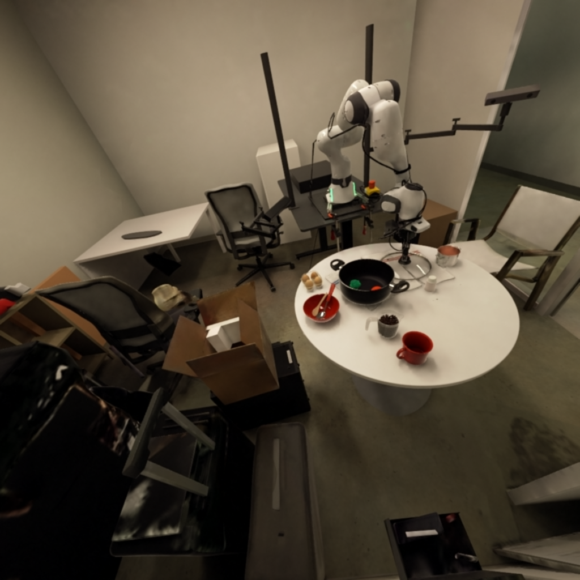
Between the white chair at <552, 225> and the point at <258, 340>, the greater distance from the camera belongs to the white chair at <552, 225>.
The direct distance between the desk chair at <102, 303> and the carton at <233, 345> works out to 70.9 cm.
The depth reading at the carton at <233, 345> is 116.0 cm.
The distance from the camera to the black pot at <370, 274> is 114.4 cm.
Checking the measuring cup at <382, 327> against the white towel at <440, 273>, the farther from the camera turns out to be the white towel.
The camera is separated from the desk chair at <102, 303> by 115.6 cm.
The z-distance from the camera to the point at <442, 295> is 97.3 cm.
